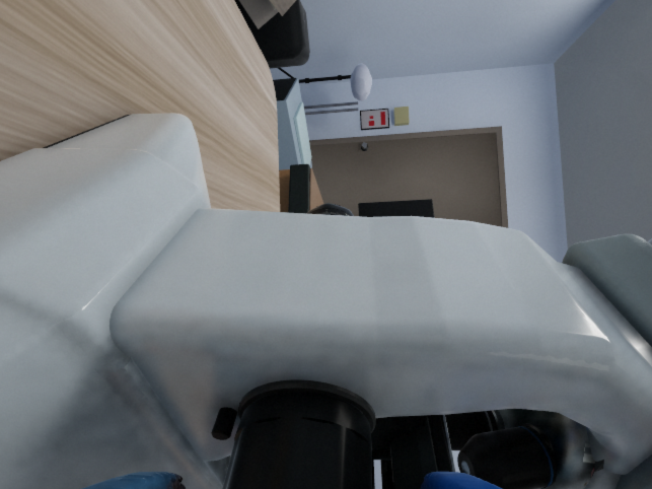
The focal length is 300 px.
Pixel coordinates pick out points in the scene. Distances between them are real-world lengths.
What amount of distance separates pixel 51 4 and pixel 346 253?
19.8 cm

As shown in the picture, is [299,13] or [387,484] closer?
[387,484]

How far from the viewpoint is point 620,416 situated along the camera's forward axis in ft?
0.308

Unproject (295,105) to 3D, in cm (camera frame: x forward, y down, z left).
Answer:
(182.4, -83.5, 17.9)

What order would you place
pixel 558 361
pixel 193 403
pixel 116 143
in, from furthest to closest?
pixel 116 143, pixel 193 403, pixel 558 361

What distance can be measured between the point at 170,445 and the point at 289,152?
179.0 cm

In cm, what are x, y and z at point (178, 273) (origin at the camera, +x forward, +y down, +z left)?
(10.4, 1.0, 4.9)

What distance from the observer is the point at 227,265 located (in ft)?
0.352

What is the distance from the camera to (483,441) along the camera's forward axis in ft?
0.450

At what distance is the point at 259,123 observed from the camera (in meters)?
0.468

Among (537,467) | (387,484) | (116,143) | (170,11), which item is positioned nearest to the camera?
(537,467)

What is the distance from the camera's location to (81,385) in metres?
0.086

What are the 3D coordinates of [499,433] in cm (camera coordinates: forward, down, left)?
(14.1, 9.0, -8.3)

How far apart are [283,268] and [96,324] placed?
54 millimetres

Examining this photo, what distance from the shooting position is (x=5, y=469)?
7.6 cm

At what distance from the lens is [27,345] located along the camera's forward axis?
0.248 ft

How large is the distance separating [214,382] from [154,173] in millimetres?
87

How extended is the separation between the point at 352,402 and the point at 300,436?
2.0cm

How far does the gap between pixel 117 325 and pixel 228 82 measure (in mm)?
355

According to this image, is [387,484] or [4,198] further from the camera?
[387,484]

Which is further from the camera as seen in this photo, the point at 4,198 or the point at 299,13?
the point at 299,13

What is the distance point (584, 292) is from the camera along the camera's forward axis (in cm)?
12.4

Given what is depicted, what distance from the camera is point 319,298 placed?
0.095 metres
